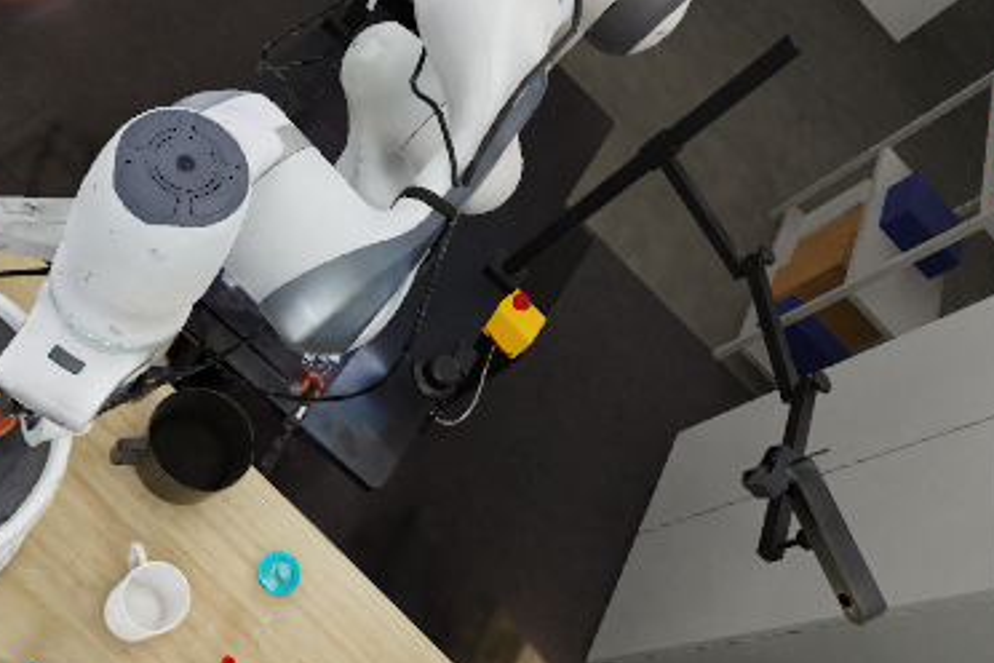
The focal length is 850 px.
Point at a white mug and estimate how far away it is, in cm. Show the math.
Position in the image: (153, 584)
Endpoints: (132, 641), (165, 563)
Size in the image = √((165 - 132)² + (641 - 563)²) = 85 px
Real size ≈ 8.9 cm
Distance from the camera = focal length · real size / size in the image = 850 · 8.9 / 85 = 89.0 cm
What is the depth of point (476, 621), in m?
2.15
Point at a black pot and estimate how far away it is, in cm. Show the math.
Position in the image: (191, 439)
Endpoints: (146, 488), (238, 406)
Size in the image = √((238 - 146)² + (488 - 406)²) = 123 px
Real size ≈ 14.2 cm
Distance from the camera = focal length · real size / size in the image = 850 · 14.2 / 123 = 98.1 cm
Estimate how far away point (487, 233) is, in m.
1.62
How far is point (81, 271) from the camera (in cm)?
47.3
